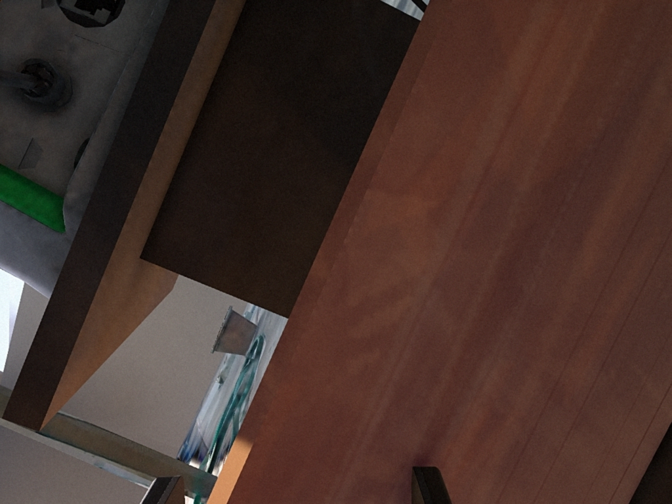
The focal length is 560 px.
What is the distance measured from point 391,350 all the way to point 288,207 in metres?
0.111

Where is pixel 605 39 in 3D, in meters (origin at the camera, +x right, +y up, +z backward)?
(0.064, 0.050, -0.133)

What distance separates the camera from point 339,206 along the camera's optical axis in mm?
112

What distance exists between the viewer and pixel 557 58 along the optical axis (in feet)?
0.413

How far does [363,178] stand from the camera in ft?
0.358

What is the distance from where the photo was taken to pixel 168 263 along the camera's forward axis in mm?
224

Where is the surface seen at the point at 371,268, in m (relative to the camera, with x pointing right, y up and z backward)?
(0.007, -0.003, -0.115)

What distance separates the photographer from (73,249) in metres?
0.173

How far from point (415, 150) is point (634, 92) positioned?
2.97 inches

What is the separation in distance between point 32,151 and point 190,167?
55mm

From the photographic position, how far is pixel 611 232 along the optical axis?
0.165m

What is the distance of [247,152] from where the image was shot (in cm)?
22.1

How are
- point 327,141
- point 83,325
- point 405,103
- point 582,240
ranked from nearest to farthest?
point 405,103 → point 582,240 → point 83,325 → point 327,141

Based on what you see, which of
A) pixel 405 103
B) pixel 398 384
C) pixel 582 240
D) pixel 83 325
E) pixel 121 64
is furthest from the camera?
pixel 121 64

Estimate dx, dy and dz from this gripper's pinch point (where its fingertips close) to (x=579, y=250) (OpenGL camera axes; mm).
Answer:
(78, 68, -3)

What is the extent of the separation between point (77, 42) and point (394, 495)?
0.183 m

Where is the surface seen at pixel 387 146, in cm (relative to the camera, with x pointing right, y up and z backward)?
(1.0, 2.0, -10.7)

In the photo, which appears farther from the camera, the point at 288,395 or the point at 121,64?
the point at 121,64

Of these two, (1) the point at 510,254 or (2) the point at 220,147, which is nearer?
(1) the point at 510,254

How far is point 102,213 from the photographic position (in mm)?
172

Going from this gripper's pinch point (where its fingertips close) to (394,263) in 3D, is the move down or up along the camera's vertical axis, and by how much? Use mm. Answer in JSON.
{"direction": "up", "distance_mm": 65}

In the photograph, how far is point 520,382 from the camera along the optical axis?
0.163m

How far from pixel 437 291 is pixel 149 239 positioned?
5.31 inches

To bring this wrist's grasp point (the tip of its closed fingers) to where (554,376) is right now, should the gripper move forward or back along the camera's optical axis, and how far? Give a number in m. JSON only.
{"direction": "forward", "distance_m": 0.020}

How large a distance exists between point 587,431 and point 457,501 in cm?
6.5

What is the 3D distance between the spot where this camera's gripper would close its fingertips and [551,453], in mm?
91
